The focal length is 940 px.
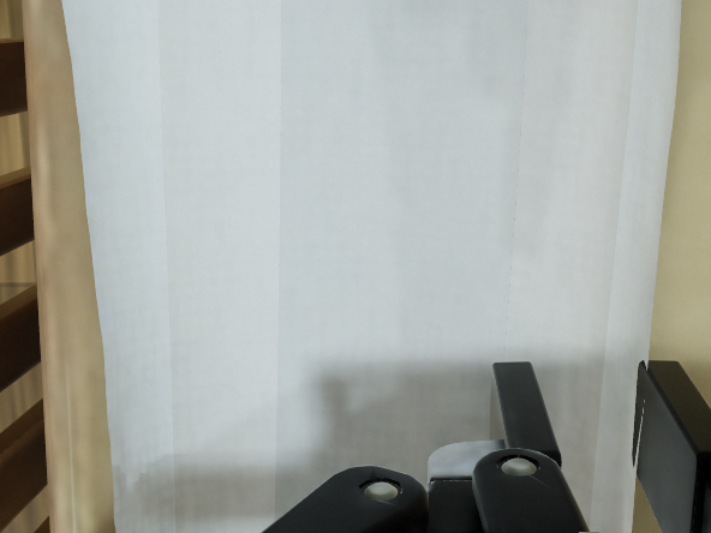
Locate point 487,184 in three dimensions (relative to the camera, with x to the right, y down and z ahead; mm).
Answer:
(27, -17, 192)

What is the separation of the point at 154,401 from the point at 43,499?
995 mm

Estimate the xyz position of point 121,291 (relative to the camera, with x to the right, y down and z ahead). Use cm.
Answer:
(-4.3, 0.4, 17.7)

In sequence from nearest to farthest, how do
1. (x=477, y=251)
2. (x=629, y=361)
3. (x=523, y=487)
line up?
(x=523, y=487) < (x=629, y=361) < (x=477, y=251)

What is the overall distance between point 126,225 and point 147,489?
0.05 m

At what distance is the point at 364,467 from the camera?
12.7 centimetres

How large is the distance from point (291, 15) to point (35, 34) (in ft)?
0.17

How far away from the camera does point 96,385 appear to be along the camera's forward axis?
8.25 inches

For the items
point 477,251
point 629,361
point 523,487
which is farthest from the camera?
point 477,251

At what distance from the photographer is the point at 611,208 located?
6.97 inches

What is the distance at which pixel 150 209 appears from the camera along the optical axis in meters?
0.18

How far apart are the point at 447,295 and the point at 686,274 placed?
51 mm

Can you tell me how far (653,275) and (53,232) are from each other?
12.3cm

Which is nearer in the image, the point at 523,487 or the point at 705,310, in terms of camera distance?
the point at 523,487

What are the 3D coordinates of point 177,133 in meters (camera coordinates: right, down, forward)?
(-0.035, -0.026, 0.184)

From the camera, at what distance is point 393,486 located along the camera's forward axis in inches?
4.81

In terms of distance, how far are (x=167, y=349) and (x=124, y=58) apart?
5.7cm

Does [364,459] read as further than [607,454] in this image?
Yes

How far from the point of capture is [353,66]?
0.19m

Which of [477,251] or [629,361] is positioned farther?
[477,251]

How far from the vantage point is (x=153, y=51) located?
0.18 metres

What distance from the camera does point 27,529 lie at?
3.648ft

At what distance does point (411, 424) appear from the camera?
0.684 feet
